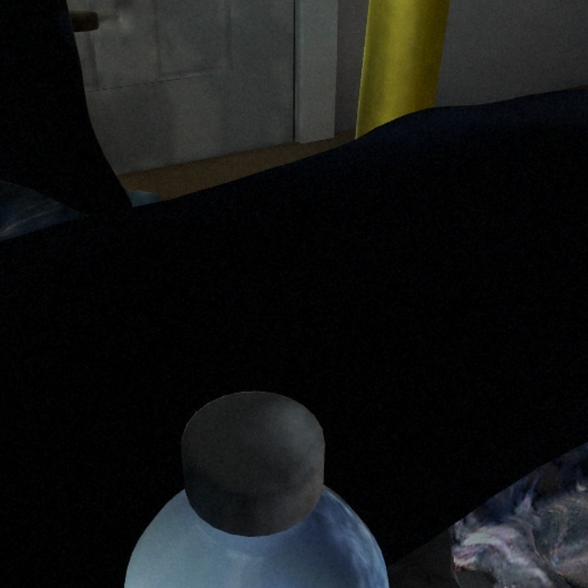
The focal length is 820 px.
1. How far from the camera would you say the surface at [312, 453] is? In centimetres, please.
Somewhere near 16.1 centimeters.
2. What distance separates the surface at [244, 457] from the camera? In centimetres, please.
Roughly 16.0 centimeters.
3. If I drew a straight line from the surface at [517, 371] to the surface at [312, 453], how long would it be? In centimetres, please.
Approximately 17.0 centimeters.
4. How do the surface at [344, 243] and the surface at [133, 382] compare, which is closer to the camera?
It's the surface at [133, 382].
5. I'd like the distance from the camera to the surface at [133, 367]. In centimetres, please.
Maybe 27.8 centimeters.
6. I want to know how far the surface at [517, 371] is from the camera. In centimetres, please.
It's 31.1 centimeters away.
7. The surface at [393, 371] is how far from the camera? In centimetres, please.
Depth: 30.2 centimeters.
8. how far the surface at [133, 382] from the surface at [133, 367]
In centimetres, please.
About 0.5 centimeters apart.
